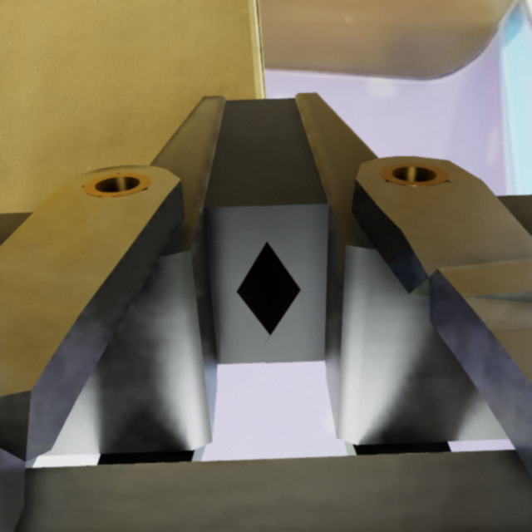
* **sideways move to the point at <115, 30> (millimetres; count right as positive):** -66
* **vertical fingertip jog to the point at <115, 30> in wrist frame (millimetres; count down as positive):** -8
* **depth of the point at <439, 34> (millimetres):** 443
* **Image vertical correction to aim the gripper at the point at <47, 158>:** down
